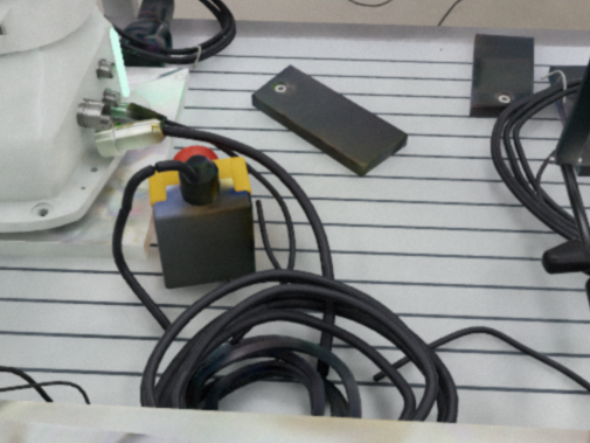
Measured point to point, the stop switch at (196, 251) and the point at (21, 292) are 140 millimeters apart.
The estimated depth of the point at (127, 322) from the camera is 584 millimeters.
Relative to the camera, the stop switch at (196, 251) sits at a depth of 577 millimeters.
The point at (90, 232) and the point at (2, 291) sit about 77 millimeters from each other.
